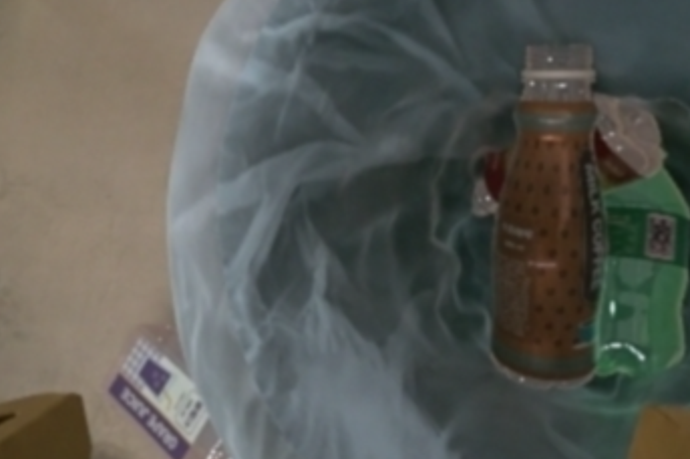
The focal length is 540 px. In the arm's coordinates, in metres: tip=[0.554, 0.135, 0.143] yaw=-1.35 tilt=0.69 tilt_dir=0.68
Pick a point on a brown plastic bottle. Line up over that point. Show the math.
Brown plastic bottle: pixel (548, 278)
Going straight down, the gripper lands at: (511, 348)
Gap right in the picture ≈ 0.021 m
Gap up in the picture ≈ 0.035 m
Picture right, in the arm's axes = (cos(yaw), sin(yaw)) = (cos(-1.35), sin(-1.35)) = (0.219, -0.976)
Picture up, in the arm's axes = (-sin(yaw), cos(yaw)) = (0.976, 0.219)
Move = gap right * picture right + gap up * picture up = 0.021 * (0.219, -0.976) + 0.035 * (0.976, 0.219) = (0.039, -0.013) m
Goal = tip + move = (0.554, 0.135) + (0.039, -0.013) = (0.593, 0.122) m
Distance to move = sqrt(0.039^2 + (-0.013)^2) = 0.041 m
Lined up before the move (within 0.02 m)? 0.041 >= 0.02, so no
